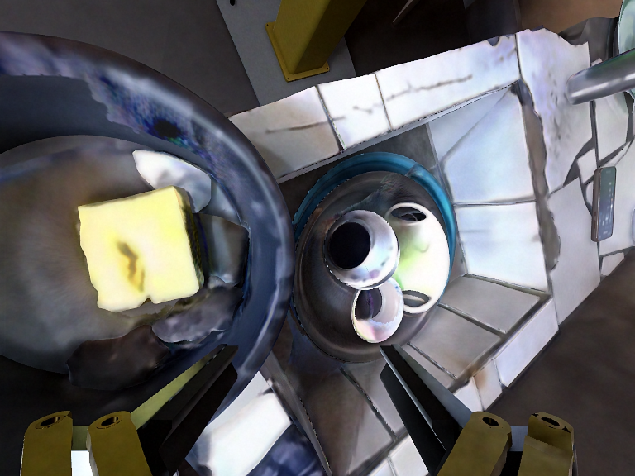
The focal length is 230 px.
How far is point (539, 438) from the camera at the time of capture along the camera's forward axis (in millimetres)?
67

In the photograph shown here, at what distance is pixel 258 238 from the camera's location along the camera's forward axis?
0.198 meters

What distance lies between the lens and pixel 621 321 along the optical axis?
0.494 meters

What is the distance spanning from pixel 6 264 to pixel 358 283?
42.4cm

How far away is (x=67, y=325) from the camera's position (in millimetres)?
172

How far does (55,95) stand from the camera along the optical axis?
13.6 cm

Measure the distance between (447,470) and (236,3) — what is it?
1165 millimetres

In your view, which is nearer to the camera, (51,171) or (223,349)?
(223,349)

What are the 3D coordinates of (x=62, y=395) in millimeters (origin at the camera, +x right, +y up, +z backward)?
(-180, -111, -162)

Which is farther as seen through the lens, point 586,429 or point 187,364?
point 586,429

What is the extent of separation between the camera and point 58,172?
0.163 metres

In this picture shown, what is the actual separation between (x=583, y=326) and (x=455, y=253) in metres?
0.290

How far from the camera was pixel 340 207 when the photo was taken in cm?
49.3

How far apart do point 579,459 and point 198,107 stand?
25.90 inches

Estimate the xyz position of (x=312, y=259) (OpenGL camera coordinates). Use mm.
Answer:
(-11, -44, -480)

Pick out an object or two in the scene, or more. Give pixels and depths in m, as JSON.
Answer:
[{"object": "metal cup", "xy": [612, 73], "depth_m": 0.394}, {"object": "yellow sponge", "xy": [136, 229], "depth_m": 0.174}, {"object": "black smartphone", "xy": [607, 187], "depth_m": 0.537}, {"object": "white green oval dish", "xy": [426, 241], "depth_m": 0.500}, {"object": "white cup", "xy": [370, 251], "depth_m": 0.490}]

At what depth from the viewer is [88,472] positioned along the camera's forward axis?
0.065 metres

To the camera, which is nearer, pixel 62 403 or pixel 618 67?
pixel 62 403
